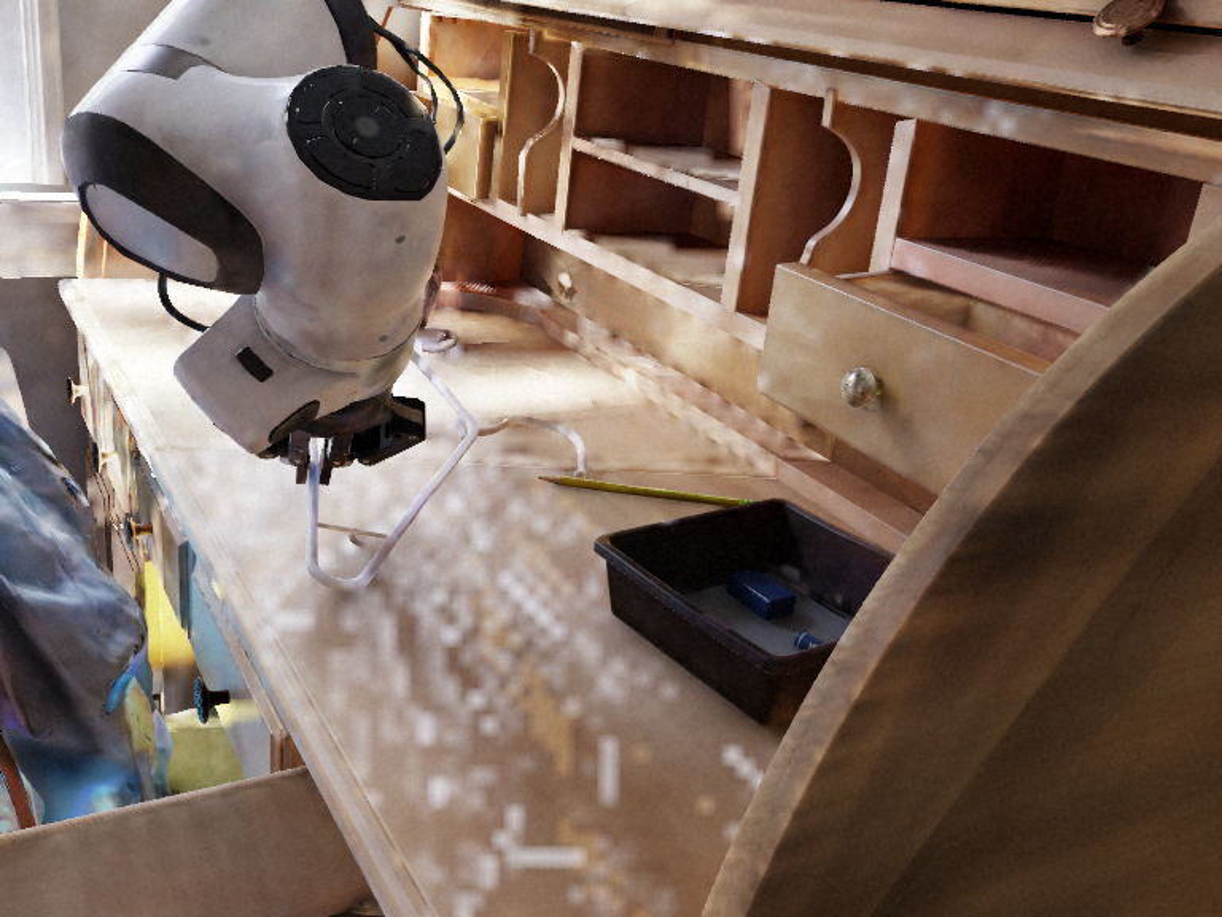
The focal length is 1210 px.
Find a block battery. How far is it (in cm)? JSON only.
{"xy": [756, 588], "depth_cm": 79.5}
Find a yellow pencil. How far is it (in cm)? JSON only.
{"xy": [727, 502], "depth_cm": 95.3}
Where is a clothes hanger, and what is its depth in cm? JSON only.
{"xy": [470, 422], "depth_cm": 95.1}
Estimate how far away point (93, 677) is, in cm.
76.6
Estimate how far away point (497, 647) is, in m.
0.723
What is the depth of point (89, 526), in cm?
87.3
